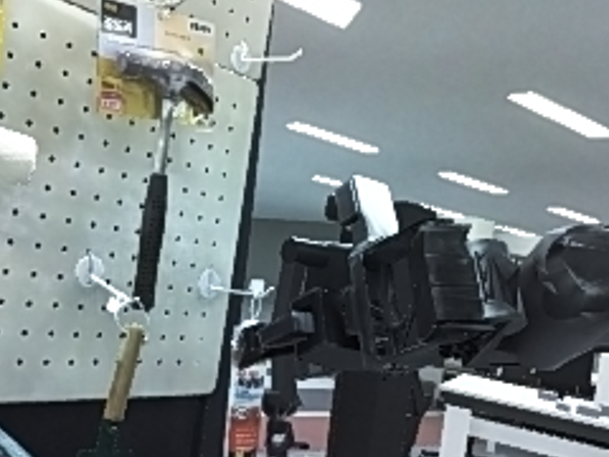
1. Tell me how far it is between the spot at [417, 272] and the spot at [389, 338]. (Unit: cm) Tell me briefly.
Around 7.2 cm.
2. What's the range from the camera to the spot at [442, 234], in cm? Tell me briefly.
49.9 cm from the camera.
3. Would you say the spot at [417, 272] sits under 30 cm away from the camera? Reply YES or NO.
NO
